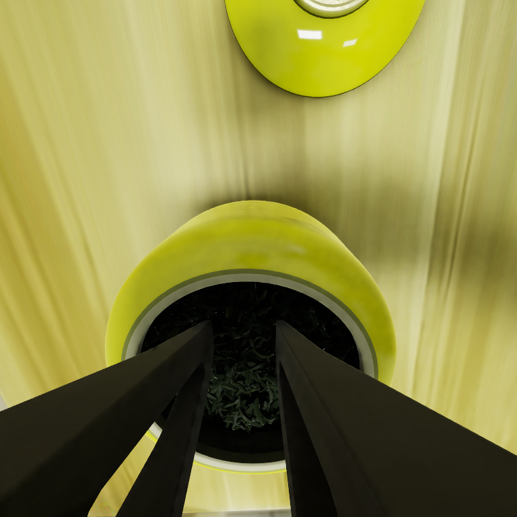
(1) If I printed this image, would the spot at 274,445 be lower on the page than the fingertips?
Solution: Yes.
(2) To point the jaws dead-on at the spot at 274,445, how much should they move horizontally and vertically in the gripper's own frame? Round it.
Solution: Move 1 cm right and 7 cm down.
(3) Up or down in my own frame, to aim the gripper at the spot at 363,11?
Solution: Go up.
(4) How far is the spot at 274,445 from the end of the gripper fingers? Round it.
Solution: Distance is 8 cm.
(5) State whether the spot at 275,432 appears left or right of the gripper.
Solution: Going by the photo, right.
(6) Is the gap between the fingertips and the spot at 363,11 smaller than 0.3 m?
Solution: yes
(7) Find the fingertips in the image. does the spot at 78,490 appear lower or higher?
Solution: In the image, the spot at 78,490 appears lower than the fingertips.
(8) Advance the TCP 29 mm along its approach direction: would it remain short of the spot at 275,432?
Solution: no
